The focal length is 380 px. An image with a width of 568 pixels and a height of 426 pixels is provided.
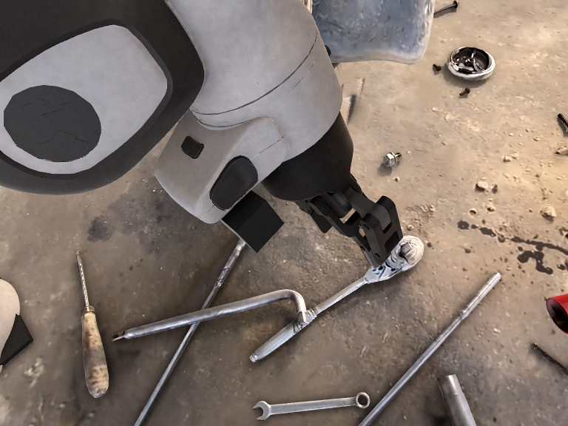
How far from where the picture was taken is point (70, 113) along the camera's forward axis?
14.7 centimetres

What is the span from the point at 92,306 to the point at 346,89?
0.52 m

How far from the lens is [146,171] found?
633 mm

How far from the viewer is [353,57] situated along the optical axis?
315 mm

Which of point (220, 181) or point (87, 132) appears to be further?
point (220, 181)

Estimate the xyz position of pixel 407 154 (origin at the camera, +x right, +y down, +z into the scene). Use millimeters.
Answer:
(187, -88, 573)

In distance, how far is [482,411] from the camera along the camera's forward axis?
412 mm

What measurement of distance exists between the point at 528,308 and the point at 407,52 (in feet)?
1.11

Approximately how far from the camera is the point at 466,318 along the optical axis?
457mm

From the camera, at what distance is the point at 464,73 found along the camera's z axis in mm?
610

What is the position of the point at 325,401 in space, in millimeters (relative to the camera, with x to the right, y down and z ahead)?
(48, 216, 433)

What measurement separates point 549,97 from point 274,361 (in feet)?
1.85

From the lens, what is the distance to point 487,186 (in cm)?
52.6

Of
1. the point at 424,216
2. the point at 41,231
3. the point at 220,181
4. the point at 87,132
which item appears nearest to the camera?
the point at 87,132

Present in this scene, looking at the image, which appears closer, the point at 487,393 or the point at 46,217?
the point at 487,393

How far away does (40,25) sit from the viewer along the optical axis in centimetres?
12.9

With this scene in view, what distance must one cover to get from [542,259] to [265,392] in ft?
1.24
